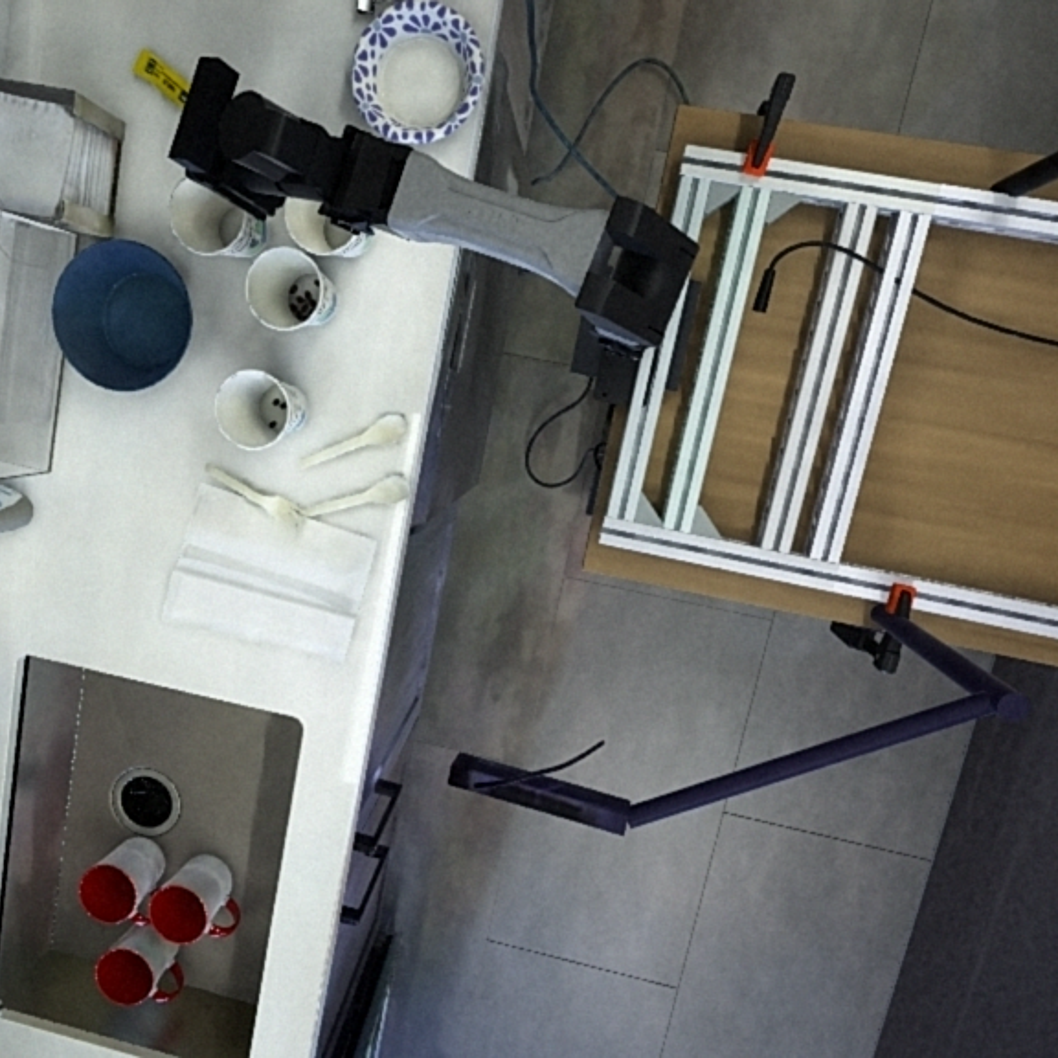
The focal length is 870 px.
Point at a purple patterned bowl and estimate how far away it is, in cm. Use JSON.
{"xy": [438, 81], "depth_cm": 100.2}
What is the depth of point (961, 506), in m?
1.113
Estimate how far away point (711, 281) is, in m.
1.117
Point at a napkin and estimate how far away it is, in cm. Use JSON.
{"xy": [13, 129], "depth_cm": 98.7}
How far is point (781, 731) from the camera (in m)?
1.928
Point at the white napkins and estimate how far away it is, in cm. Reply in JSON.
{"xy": [243, 579], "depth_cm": 112.3}
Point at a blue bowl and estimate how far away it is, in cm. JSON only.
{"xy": [131, 300], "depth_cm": 108.7}
